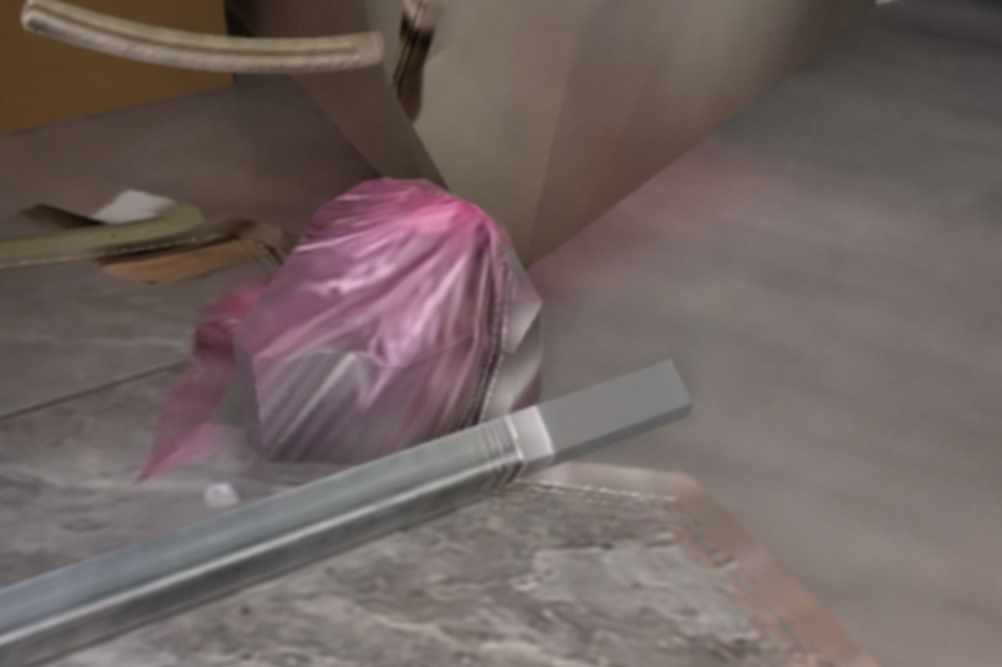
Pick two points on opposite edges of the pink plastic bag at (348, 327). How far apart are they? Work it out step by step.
True size ≈ 14.6 cm
Endpoints: (236, 366), (523, 268)
Apparent size = √((523 - 236)² + (366 - 268)²) = 303 px
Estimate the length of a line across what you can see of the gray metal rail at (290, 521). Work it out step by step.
True size ≈ 3.0 cm
Endpoints: (281, 493), (303, 557)
Apparent size = √((303 - 281)² + (557 - 493)²) = 68 px
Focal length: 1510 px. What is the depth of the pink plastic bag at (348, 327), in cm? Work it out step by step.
Distance from the camera = focal length · true size / apparent size = 1510 · 14.6 / 303 = 72.8 cm
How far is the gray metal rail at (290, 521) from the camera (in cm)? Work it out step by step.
Distance from the camera = focal length · true size / apparent size = 1510 · 3.0 / 68 = 66.6 cm
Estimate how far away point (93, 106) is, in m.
1.013
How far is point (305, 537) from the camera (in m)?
0.670
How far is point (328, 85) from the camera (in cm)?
99.7
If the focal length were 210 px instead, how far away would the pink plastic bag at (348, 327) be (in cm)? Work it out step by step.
Distance from the camera = focal length · true size / apparent size = 210 · 14.6 / 303 = 10.1 cm
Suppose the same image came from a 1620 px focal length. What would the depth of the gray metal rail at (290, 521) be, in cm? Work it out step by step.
Distance from the camera = focal length · true size / apparent size = 1620 · 3.0 / 68 = 71.5 cm
